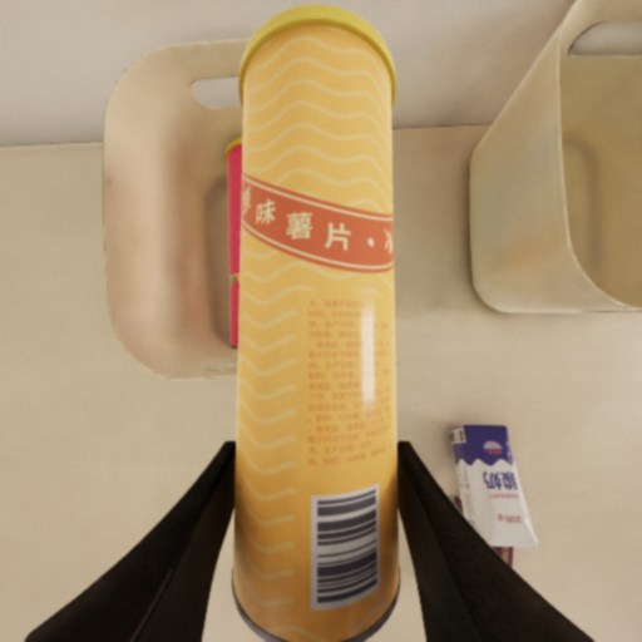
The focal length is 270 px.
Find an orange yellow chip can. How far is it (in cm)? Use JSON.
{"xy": [326, 589], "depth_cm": 8.1}
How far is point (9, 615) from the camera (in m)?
0.31
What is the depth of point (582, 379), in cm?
32.2
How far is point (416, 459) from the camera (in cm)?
10.4
